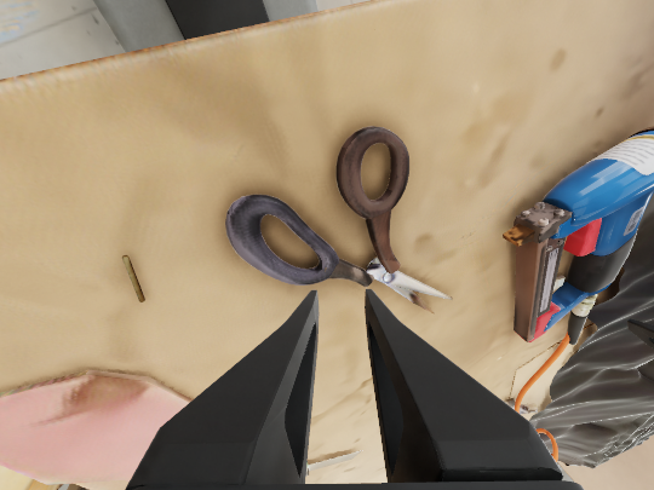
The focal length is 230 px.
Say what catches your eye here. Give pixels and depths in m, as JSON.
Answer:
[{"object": "scissors", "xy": [245, 246], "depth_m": 0.130}]

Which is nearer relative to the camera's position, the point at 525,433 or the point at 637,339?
the point at 525,433

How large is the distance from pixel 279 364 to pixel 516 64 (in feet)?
0.647

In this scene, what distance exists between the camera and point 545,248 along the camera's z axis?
0.177m

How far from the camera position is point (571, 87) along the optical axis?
14.5cm

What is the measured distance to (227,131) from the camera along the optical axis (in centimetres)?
11.0

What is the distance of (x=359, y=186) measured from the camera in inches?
5.13

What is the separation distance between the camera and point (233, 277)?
0.487ft

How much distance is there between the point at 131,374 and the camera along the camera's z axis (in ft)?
0.537

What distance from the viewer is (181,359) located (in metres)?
0.169

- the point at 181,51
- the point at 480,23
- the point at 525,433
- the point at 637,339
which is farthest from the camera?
the point at 637,339

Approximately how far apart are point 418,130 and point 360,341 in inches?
6.96

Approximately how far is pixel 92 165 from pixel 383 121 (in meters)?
0.137

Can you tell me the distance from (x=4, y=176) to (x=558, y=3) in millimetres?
279

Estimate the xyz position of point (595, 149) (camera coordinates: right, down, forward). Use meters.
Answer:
(0.222, -0.080, 0.178)

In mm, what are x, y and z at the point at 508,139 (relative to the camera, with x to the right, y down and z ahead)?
(126, -73, 152)

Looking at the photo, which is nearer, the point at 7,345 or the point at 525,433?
the point at 525,433

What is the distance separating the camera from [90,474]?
0.629 feet
